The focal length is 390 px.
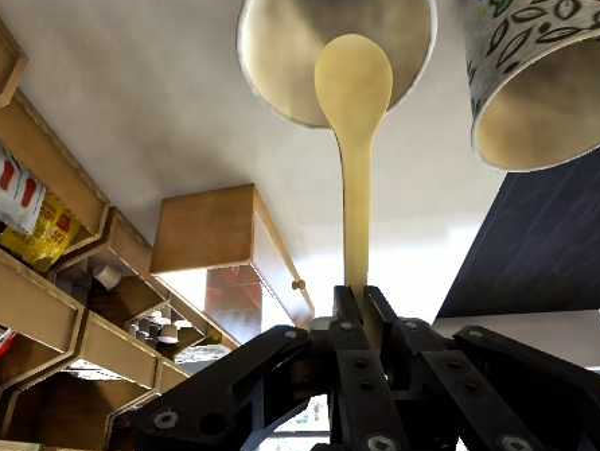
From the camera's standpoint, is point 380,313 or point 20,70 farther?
point 20,70

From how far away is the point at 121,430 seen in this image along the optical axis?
61.0cm

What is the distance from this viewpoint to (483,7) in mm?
250

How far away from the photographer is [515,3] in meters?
0.23

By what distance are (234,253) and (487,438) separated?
328mm

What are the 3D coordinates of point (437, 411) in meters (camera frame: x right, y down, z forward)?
(0.037, 0.051, 0.099)

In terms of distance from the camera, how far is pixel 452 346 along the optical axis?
12.0cm

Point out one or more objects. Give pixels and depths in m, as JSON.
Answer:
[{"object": "cream spoon", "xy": [342, 70], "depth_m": 0.198}, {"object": "wooden tea box", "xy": [237, 268], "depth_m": 0.387}]

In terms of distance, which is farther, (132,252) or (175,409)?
(132,252)

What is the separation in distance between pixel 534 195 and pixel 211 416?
2078mm

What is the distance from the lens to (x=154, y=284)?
1.727 ft

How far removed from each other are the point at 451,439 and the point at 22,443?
13.47 inches

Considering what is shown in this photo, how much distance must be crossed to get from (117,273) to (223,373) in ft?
1.69

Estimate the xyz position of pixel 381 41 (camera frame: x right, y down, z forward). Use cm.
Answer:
(4.5, -9.8, 23.5)

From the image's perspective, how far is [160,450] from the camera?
73 mm

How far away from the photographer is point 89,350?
37.5 centimetres

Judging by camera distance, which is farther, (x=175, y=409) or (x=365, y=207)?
(x=365, y=207)

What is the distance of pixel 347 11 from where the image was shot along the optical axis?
264 millimetres
